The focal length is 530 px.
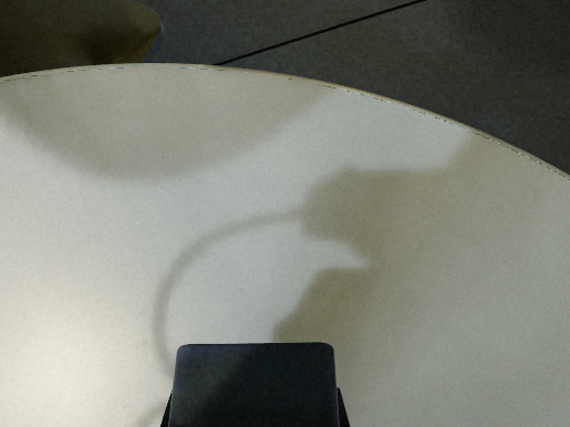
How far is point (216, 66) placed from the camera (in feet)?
1.009

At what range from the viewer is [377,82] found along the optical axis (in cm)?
145.6

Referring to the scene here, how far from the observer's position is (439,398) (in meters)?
0.289

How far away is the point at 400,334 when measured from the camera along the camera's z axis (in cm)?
29.2

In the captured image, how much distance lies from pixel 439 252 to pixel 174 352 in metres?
0.156

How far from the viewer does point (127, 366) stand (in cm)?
28.4

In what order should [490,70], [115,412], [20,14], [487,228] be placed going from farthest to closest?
[490,70] > [20,14] > [487,228] > [115,412]

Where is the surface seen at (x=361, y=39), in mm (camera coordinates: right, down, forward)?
(213, -488, 1470)

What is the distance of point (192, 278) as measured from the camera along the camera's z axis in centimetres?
29.1

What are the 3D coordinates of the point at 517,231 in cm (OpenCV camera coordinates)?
(13.0, 1.0, 30.2)

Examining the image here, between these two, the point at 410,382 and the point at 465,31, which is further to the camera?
the point at 465,31

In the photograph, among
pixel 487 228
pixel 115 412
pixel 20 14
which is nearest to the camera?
pixel 115 412

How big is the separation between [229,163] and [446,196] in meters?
0.124

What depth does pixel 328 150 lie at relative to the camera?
303mm

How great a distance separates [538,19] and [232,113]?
58.52 inches

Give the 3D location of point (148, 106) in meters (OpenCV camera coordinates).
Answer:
(-0.079, -0.062, 0.302)

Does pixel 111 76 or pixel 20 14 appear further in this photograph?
pixel 20 14

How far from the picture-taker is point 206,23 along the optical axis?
1.461 metres

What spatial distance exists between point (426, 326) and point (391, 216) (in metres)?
0.063

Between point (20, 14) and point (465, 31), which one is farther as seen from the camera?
point (465, 31)

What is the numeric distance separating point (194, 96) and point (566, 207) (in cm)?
22.1

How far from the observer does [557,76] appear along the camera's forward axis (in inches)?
58.08

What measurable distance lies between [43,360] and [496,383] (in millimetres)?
243
